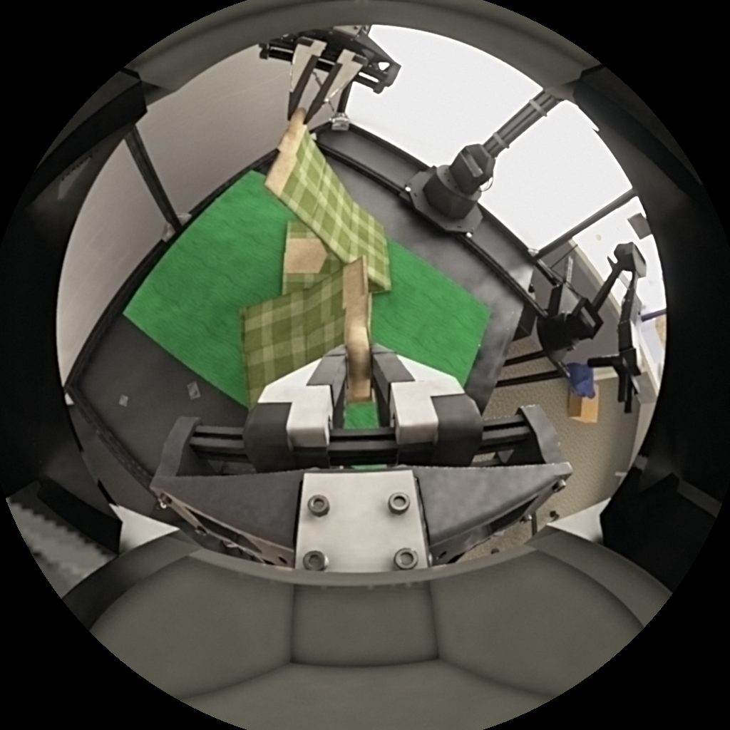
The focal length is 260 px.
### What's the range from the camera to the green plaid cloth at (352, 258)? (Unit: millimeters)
351 mm.

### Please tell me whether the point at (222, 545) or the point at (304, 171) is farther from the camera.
The point at (222, 545).

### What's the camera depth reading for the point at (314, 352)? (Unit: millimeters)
230 mm.

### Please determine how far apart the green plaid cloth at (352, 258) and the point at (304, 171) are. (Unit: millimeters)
142 mm.

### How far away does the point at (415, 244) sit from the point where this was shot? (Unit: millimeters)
537 mm.

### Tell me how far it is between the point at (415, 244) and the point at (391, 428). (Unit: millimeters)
541 mm.

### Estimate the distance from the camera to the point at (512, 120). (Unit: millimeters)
297 mm.

